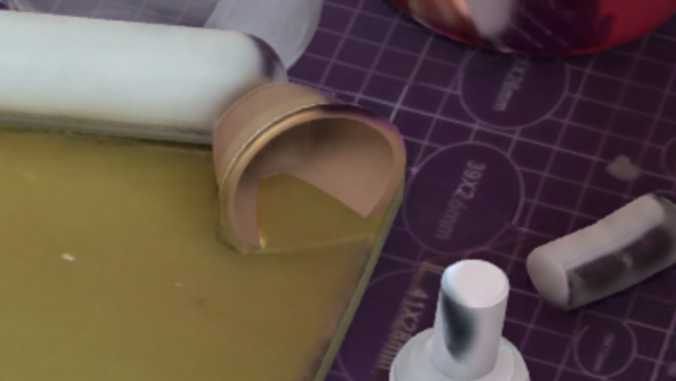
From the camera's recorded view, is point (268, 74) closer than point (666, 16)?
Yes

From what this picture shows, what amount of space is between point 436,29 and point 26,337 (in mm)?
151

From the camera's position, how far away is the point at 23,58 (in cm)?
83.0

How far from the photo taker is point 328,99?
32.07 inches

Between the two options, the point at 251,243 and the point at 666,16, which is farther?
the point at 666,16

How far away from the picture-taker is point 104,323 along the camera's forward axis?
799mm

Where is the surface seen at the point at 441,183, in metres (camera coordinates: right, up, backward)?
(0.025, 0.002, -0.856)

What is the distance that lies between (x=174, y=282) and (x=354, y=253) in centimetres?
4.2

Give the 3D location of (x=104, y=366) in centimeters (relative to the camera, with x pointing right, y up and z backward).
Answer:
(-5.1, -3.9, -79.0)

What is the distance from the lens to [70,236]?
819 mm

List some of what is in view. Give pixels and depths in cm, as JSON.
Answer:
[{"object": "tan curved shell", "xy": [338, 132], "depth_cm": 83.5}, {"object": "white rolling pin", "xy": [168, 96], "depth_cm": 82.6}]

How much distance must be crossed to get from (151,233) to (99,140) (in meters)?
0.033

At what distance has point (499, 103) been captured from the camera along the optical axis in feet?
2.881

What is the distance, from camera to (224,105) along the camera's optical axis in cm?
82.4

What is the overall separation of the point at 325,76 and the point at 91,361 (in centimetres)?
12.3

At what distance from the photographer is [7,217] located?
32.36 inches

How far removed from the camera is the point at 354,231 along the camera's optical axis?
82.6 centimetres

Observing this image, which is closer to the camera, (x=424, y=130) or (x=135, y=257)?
(x=135, y=257)
